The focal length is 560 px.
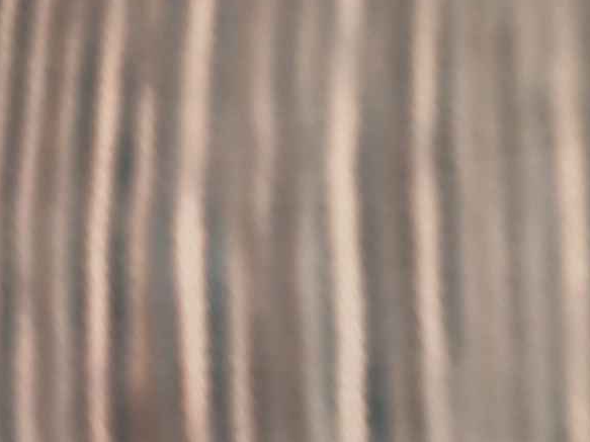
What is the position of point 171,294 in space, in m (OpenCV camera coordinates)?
(-0.011, 0.006, 0.049)

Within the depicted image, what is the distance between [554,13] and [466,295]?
0.03 meters

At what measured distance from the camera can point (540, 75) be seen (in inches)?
1.93

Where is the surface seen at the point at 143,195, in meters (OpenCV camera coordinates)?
(-0.013, -0.002, 0.050)

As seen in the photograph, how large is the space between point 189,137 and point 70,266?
0.051 feet

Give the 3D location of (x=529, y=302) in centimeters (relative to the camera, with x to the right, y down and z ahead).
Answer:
(2.0, 0.7, 4.7)

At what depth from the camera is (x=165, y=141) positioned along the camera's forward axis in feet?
0.17

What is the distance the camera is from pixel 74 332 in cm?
5.0

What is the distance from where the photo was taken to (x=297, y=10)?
5.1cm

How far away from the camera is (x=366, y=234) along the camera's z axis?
48 millimetres

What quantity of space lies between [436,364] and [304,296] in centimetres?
1.3

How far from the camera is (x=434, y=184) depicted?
0.05m

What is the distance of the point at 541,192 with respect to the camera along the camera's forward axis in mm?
48

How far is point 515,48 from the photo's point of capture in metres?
0.05

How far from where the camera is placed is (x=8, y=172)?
0.169ft

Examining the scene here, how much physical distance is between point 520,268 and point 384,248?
0.038 ft
